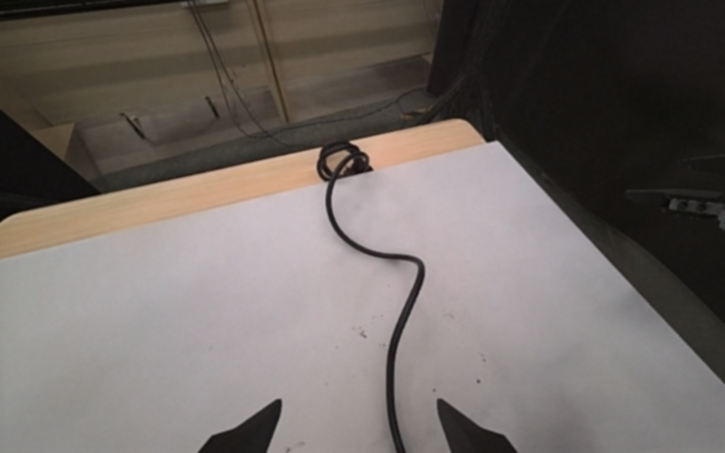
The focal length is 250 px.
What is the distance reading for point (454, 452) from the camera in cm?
9.2

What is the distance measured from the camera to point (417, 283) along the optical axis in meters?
0.233

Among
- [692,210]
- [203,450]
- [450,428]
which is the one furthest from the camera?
[692,210]

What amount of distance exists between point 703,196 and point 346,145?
1.134ft

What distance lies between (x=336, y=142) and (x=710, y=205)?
38.4cm

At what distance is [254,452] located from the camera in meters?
0.085

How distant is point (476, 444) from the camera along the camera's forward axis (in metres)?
0.077

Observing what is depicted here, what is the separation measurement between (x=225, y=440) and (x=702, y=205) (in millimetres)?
359

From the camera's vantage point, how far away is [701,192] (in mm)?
212

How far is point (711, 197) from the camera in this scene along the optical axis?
0.669ft

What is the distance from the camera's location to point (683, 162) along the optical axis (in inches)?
11.28

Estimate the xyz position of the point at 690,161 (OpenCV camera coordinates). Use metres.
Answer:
(0.365, -0.072, 0.282)

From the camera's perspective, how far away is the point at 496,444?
0.077m

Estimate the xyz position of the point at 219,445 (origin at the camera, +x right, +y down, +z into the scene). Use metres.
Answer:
(-0.043, 0.067, 0.077)

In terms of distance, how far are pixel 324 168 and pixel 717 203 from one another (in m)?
0.405

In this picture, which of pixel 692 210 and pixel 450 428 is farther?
pixel 692 210

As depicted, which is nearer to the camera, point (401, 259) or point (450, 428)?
point (450, 428)
